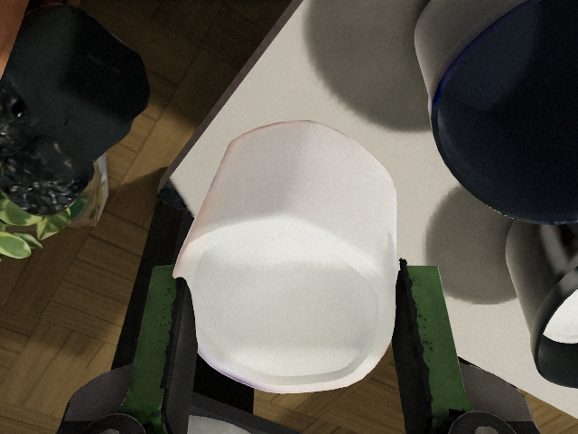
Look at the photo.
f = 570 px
which farther the small white pot at column 275, row 324 or the spot at column 93, row 121: The spot at column 93, row 121
which farther the spot at column 175, row 24 or the spot at column 313, row 251: The spot at column 175, row 24
which farther the spot at column 91, row 137 or the spot at column 255, row 341: The spot at column 91, row 137
